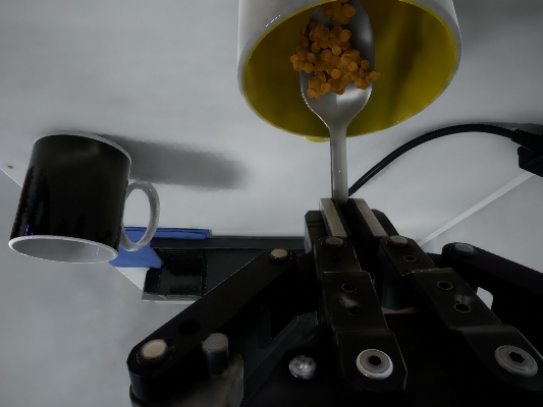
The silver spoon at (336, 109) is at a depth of seventeen centimetres.
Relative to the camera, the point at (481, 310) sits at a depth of nine centimetres.
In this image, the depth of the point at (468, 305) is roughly nine centimetres.
